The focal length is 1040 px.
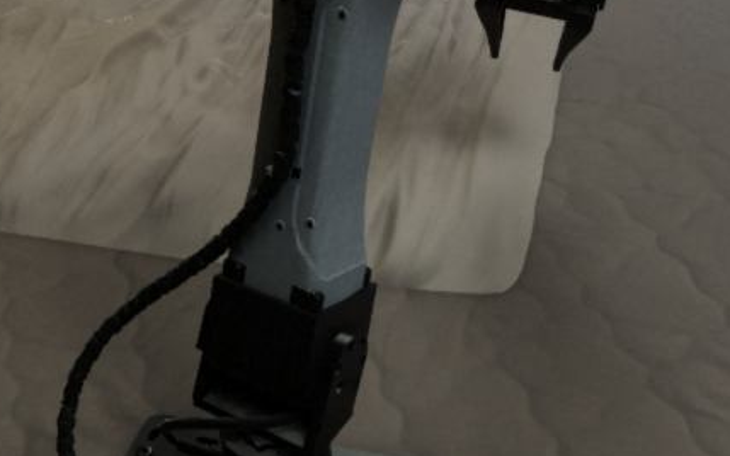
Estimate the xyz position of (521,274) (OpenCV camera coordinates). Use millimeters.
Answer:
(120, 36, 793)

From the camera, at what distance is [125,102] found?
3.160 ft

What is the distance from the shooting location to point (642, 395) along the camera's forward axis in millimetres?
694

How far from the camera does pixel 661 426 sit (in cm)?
67.2

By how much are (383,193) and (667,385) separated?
0.910ft

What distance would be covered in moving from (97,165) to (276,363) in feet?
1.332

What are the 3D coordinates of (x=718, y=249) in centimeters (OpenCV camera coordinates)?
(27.9, 1.7, 81.1)

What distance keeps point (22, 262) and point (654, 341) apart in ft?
1.575

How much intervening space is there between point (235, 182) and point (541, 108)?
0.299 m

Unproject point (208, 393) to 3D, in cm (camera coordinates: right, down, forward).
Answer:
(-8.8, 9.3, 59.2)

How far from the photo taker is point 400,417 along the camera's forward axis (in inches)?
26.98

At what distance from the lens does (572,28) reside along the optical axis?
30.64 inches

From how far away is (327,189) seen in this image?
0.520m

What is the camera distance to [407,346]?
2.416 feet

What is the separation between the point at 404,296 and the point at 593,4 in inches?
10.18

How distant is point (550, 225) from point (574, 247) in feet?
0.106

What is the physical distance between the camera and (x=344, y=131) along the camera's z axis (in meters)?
0.515

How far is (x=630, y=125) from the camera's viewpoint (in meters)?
0.955
